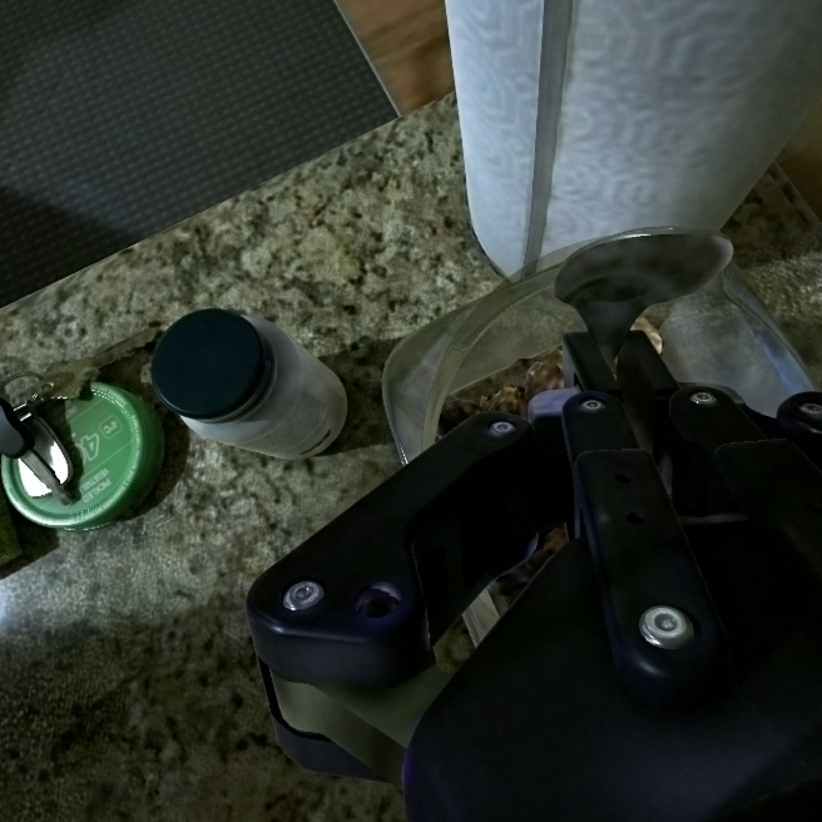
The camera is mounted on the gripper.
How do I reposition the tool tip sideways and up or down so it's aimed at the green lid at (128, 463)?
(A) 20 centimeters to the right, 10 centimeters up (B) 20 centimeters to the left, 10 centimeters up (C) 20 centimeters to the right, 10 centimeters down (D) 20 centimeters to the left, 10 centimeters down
(D)
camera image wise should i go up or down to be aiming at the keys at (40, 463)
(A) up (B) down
(B)
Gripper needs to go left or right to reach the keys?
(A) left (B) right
(A)
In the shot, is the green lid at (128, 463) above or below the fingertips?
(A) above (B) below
(B)
